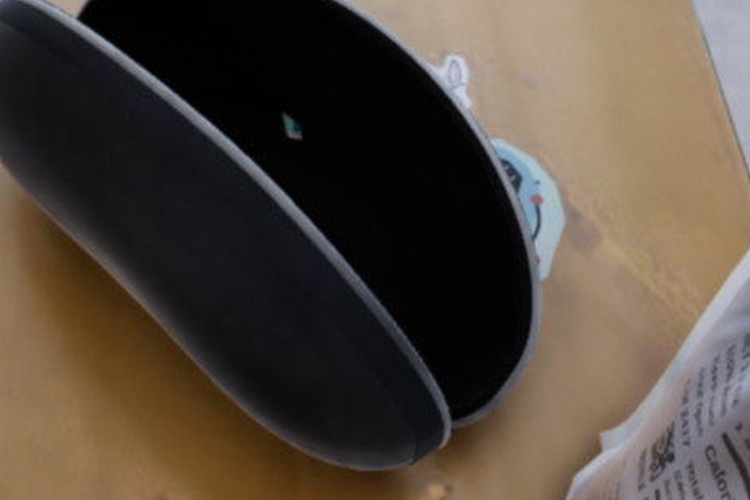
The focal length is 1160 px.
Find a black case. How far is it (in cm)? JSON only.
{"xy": [298, 269], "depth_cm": 23.9}
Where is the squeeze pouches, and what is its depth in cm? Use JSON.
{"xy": [749, 471], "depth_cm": 21.8}
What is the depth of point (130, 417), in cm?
29.3
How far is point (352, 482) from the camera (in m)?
0.29
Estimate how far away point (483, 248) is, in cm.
31.6
